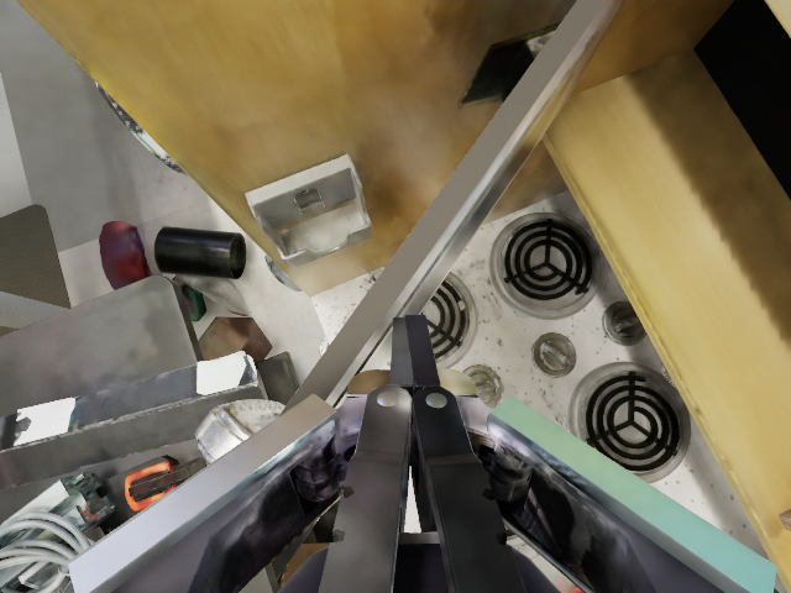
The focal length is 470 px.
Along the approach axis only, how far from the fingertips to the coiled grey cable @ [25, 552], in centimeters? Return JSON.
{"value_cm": 5.9}

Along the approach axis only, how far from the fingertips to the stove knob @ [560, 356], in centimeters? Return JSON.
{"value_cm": 29.1}

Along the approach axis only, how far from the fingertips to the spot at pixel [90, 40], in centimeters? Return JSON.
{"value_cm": 4.7}

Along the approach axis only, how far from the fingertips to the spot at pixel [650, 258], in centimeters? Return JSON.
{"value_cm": 15.7}

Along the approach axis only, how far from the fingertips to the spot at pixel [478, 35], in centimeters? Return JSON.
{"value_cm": 14.0}

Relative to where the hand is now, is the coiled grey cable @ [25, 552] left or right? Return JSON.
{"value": "left"}

